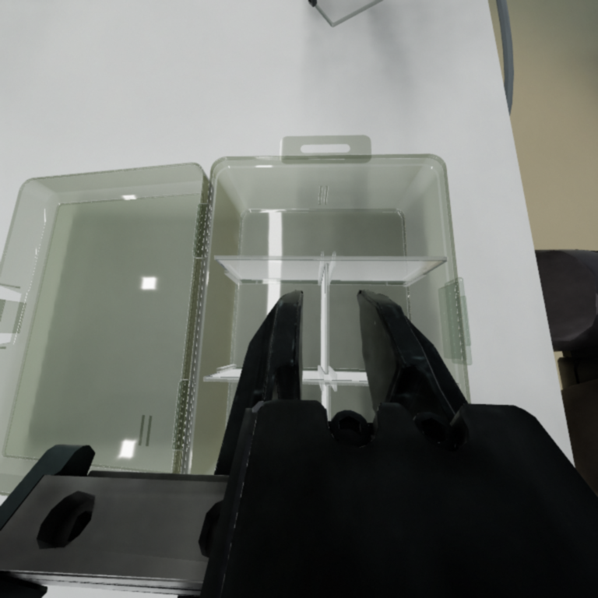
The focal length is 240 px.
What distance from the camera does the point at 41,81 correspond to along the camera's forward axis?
194 millimetres

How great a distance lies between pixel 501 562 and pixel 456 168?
20.4cm

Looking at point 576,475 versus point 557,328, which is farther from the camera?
point 557,328

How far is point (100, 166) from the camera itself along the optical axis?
17.7cm

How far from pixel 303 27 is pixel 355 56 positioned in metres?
0.05

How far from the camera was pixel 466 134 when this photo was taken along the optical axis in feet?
0.56

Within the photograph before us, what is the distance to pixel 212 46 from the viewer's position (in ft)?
0.64

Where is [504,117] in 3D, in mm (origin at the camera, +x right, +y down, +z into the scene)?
(145, -128, 171)

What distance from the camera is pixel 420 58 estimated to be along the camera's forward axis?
184mm

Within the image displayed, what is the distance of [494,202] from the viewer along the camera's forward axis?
16.0 cm

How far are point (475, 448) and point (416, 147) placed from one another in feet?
0.65

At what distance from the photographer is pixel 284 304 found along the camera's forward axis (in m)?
0.08

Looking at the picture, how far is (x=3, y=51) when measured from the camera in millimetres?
201

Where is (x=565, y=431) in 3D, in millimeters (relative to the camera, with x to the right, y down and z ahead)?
(147, 73, 133)

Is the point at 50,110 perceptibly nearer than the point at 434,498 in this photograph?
No

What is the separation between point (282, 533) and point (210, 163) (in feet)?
0.67

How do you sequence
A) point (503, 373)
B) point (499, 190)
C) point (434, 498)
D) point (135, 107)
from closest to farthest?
point (434, 498)
point (503, 373)
point (499, 190)
point (135, 107)

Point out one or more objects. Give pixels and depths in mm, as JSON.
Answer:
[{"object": "short clear divider", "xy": [326, 304], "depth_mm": 109}, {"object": "long clear divider", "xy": [241, 262], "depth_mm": 122}]
